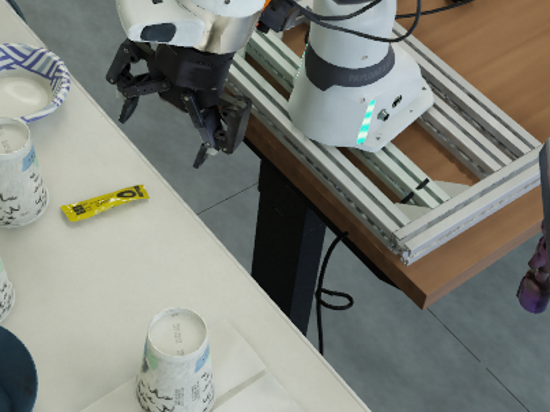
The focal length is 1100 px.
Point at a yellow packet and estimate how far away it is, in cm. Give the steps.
Pixel: (105, 200)
Opposite edges: (65, 214), (146, 191)
Size in the image = sqrt((146 - 65)**2 + (214 - 191)**2) = 84 px
Physical size ~ 10.6 cm
Depth = focal length * physical size / size in the image = 1100 * 10.6 / 84 = 138.8 cm
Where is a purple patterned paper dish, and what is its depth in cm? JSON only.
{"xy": [40, 76], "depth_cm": 147.6}
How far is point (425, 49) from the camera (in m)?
1.734
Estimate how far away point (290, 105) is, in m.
1.601
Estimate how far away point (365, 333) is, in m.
2.290
